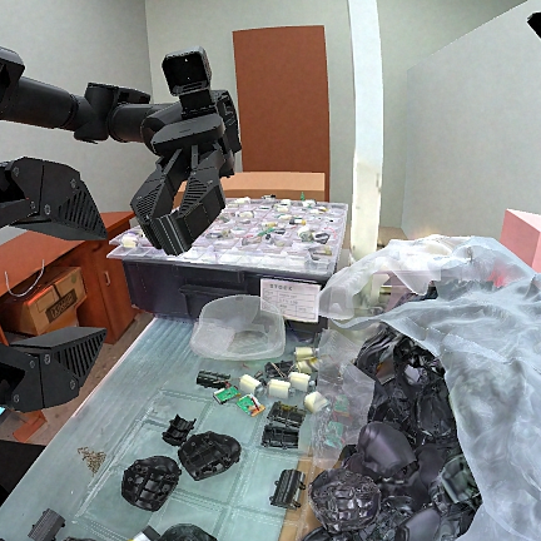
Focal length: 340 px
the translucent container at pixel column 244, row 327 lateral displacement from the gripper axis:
right by 10.1 centimetres
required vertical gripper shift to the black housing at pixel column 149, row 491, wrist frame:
down by 19.7 centimetres
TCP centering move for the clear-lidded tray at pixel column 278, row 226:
right by 16.2 centimetres / up by 9.8 centimetres
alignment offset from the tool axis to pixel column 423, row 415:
right by 25.3 centimetres / down by 11.1 centimetres
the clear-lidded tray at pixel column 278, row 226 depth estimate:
57.0 centimetres
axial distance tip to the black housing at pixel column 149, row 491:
7.7 centimetres
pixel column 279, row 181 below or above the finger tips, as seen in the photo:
above
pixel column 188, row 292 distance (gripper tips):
28.4 centimetres
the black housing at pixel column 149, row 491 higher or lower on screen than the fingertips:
lower
